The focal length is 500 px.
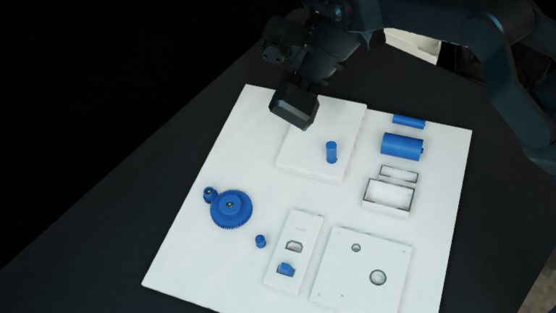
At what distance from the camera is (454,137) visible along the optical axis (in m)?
0.774

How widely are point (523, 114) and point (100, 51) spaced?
3.354 ft

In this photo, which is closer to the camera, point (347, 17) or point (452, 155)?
point (347, 17)

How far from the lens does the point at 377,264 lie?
0.660 metres

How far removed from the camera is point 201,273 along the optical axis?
687mm

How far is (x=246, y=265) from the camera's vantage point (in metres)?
0.687

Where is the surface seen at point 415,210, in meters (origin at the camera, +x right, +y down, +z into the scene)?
(0.194, 0.076, 0.709)

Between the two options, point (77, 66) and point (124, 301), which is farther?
point (77, 66)

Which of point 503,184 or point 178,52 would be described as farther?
point 178,52

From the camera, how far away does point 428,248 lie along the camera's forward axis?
67.5cm

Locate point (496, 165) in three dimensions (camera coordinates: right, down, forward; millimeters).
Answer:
(325, 13, 745)

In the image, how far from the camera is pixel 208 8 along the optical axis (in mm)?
1430

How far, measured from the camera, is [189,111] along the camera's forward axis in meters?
0.867

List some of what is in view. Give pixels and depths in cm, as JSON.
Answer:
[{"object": "large blue cylinder", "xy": [408, 143], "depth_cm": 73.6}, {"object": "thin blue rod", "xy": [404, 120], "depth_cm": 78.5}]

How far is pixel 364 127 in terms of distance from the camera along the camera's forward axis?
0.803m

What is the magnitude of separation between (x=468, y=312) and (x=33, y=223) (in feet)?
3.572

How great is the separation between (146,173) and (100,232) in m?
0.116

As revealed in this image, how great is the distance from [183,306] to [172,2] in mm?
883
